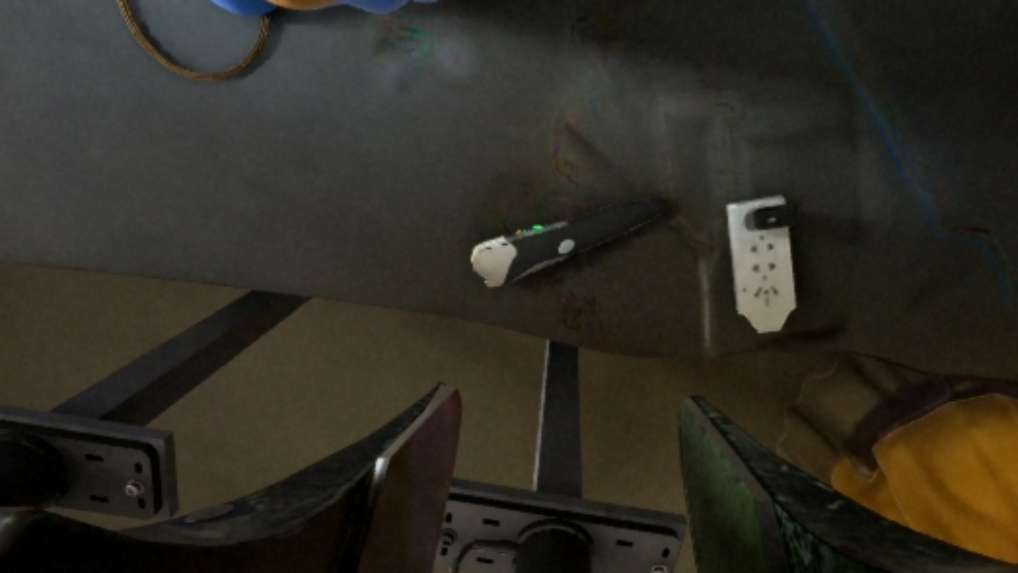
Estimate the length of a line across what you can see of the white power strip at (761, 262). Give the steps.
Physical size: about 12.2 cm
Edges: (755, 198), (768, 330)
Size in pixels = sqrt((768 - 755)^2 + (330 - 198)^2) = 133 px
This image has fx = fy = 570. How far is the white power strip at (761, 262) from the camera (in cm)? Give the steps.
Depth = focal length * physical size / size in pixels = 570 * 12.2 / 133 = 52.3 cm
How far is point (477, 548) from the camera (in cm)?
45.0
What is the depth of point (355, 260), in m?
0.546
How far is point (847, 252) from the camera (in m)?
0.510
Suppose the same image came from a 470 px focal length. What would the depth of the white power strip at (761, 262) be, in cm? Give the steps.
Depth = focal length * physical size / size in pixels = 470 * 12.2 / 133 = 43.1 cm
